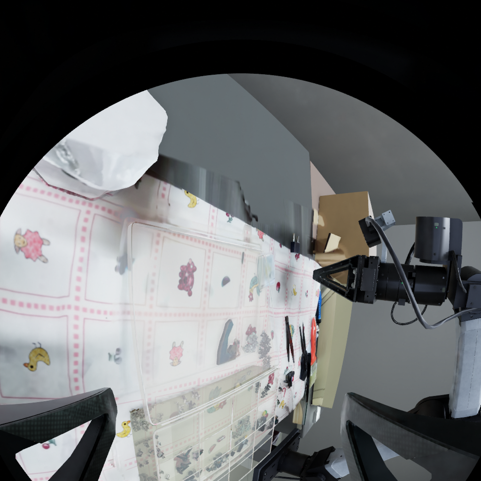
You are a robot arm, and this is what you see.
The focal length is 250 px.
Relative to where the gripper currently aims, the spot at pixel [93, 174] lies 3.8 inches left and 4.3 inches up.
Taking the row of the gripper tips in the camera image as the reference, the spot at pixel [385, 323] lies above it.
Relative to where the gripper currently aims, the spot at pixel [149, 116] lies 2.7 inches left and 6.5 inches up.
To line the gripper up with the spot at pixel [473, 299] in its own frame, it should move 12.0 inches right and 0.6 inches down.
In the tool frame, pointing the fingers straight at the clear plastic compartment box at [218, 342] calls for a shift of 0.7 inches left and 2.1 inches down.
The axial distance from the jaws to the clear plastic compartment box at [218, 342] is 6.8 inches.
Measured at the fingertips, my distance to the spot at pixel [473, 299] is 13.1 inches.
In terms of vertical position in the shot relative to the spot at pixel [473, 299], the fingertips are further down.
